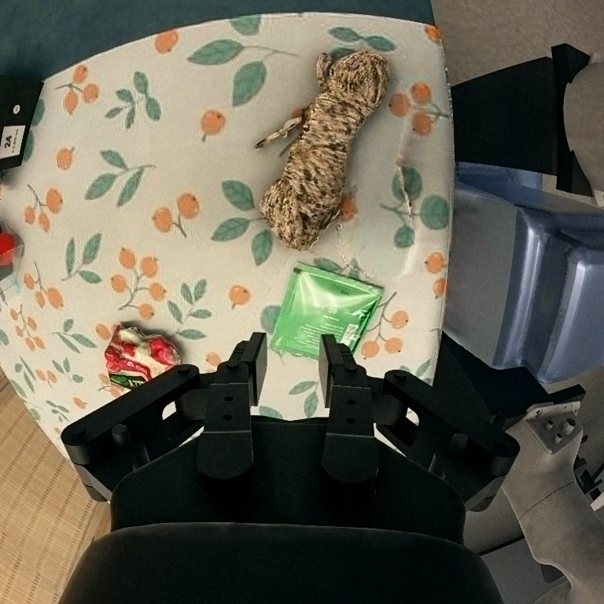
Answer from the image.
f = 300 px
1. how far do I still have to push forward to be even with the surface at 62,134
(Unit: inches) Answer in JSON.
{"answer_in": 4.3}
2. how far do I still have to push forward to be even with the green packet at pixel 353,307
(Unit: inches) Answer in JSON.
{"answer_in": 5.5}
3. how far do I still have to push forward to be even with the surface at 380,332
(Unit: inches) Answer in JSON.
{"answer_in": 6.1}
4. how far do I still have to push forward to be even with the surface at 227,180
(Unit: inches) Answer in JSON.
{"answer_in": 4.9}
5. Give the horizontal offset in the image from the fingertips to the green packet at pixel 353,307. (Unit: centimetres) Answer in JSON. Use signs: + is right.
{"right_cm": 5.6}
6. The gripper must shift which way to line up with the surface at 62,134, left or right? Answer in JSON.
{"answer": "left"}
